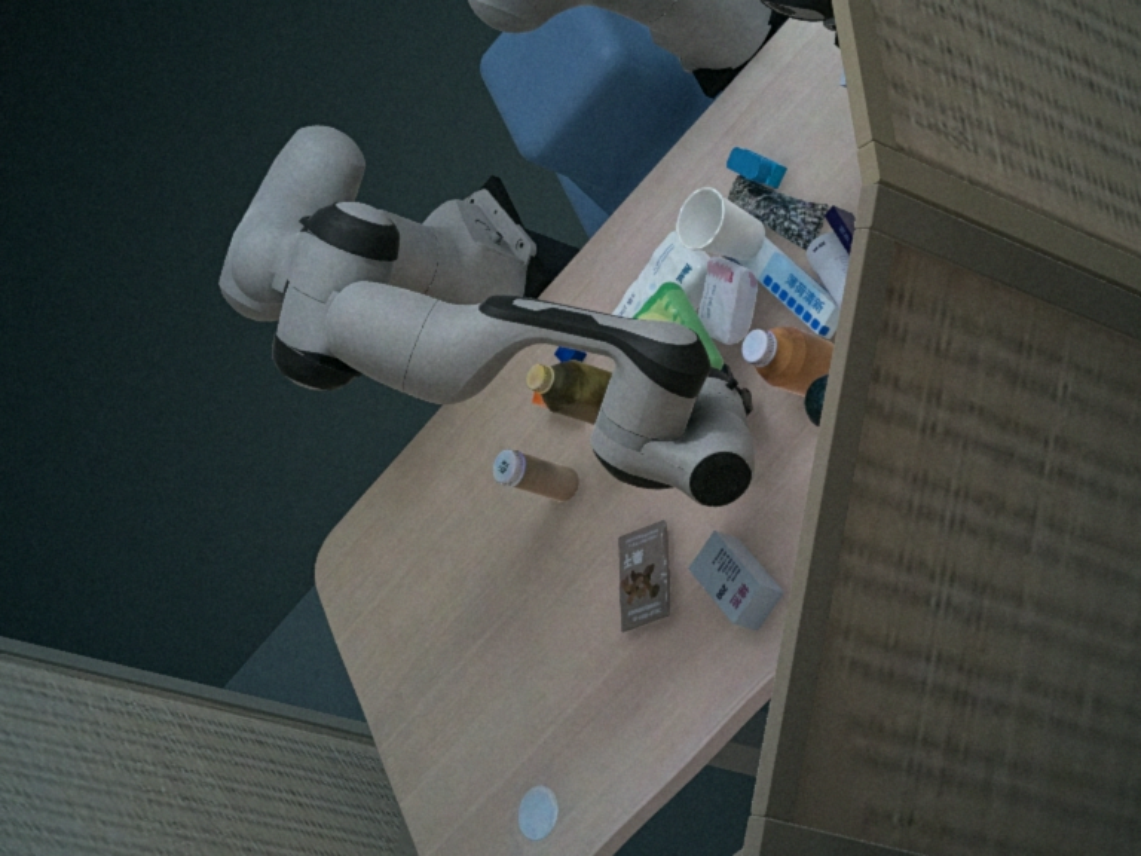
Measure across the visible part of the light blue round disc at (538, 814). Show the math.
True span ~ 6.9 cm
Endpoints: (538, 784), (538, 840)
Span in the image = 840 - 784 = 56 px
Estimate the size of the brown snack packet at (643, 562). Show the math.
True span ~ 12.0 cm
Endpoints: (643, 527), (645, 625)
Span in the image = sqrt((645 - 643)**2 + (625 - 527)**2) = 98 px
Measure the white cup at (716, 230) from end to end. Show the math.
True span ~ 10.6 cm
Endpoints: (681, 205), (754, 257)
Span in the image = sqrt((754 - 681)**2 + (257 - 205)**2) = 90 px
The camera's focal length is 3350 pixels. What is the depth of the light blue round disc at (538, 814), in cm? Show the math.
Depth = focal length * true span / span in the image = 3350 * 6.9 / 56 = 412.8 cm
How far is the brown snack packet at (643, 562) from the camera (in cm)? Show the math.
Depth = focal length * true span / span in the image = 3350 * 12.0 / 98 = 410.2 cm
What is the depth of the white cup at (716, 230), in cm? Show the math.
Depth = focal length * true span / span in the image = 3350 * 10.6 / 90 = 394.6 cm
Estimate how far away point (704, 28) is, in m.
4.043
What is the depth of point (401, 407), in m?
5.683
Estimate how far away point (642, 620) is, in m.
3.973
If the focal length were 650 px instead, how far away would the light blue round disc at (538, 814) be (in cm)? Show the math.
Depth = focal length * true span / span in the image = 650 * 6.9 / 56 = 80.1 cm
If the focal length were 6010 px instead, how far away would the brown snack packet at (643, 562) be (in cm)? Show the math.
Depth = focal length * true span / span in the image = 6010 * 12.0 / 98 = 735.9 cm
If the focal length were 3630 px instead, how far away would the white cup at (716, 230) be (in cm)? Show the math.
Depth = focal length * true span / span in the image = 3630 * 10.6 / 90 = 427.5 cm
